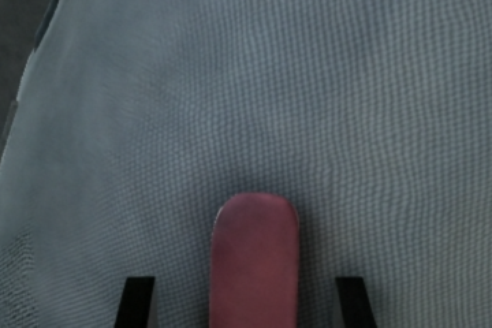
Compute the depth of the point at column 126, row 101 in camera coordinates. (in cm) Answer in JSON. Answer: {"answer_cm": 18.7}
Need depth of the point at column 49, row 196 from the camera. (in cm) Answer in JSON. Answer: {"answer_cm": 20.3}
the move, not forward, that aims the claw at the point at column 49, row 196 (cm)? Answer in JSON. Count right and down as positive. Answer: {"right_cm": -5.5, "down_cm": -1.3}
